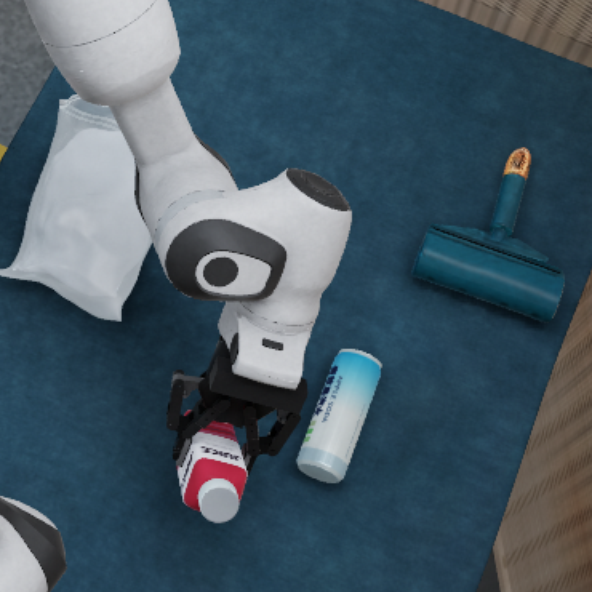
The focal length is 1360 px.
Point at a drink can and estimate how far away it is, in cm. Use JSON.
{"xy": [332, 452], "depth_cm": 150.8}
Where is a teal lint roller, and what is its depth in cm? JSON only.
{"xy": [463, 255], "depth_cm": 160.0}
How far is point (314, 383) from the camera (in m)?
1.597
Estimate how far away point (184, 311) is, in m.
1.630
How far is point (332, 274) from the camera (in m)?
1.282
